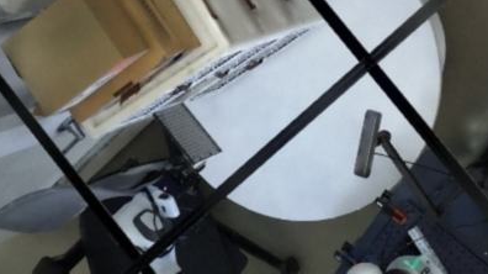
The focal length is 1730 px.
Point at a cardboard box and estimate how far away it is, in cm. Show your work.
Location: (68, 38)
Opposite edges: (24, 83), (124, 8)
Span in pixels = √((124 − 24)² + (83 − 8)²) = 125 px
Actual span ≈ 30.4 cm
Distance from the camera = focal length × actual span ÷ span in pixels = 1730 × 30.4 ÷ 125 = 420.7 cm
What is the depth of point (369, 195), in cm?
522.5
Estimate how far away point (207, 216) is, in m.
5.692
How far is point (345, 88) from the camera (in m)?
3.137
